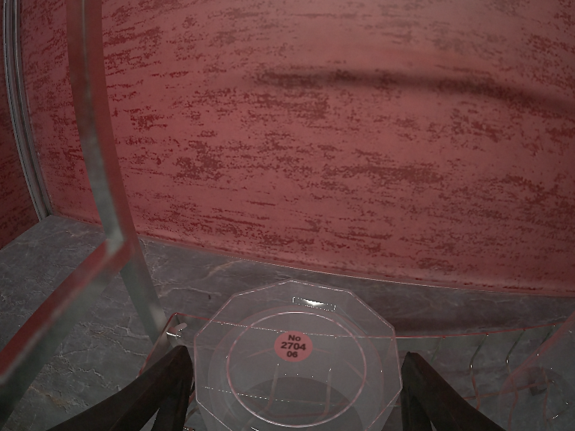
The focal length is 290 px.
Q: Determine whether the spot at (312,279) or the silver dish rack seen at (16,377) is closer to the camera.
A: silver dish rack seen at (16,377)
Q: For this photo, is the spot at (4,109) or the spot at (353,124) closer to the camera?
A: spot at (353,124)
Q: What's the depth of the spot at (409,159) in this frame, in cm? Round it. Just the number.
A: 27
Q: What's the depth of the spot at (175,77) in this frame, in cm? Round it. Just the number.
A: 29
